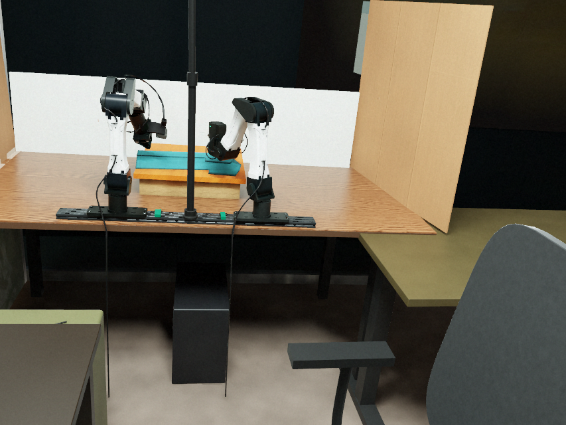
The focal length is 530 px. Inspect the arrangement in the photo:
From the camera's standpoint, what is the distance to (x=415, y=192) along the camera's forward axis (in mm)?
2161

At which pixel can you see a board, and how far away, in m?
(153, 177), 2.031 m

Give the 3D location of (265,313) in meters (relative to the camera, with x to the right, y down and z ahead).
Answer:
(-0.090, 0.520, 2.726)

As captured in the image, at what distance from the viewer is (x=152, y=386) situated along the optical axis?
2133mm

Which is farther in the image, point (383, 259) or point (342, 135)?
point (342, 135)

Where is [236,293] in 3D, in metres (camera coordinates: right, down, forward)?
(-0.254, 0.444, 2.876)

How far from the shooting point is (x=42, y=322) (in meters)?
1.63

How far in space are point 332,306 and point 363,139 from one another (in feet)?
3.00

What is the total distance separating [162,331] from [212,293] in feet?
1.61

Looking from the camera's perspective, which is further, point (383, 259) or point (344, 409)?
point (344, 409)

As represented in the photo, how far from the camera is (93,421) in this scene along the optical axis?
1.31m

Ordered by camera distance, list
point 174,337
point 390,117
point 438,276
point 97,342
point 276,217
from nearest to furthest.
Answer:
point 97,342
point 438,276
point 276,217
point 174,337
point 390,117

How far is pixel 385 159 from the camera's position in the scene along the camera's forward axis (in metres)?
2.38

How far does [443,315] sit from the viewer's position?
2.88m

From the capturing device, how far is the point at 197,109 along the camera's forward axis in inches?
98.24

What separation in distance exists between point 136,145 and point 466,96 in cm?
150.2

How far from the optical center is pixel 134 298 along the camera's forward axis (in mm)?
2730

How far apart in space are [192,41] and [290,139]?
1.05m
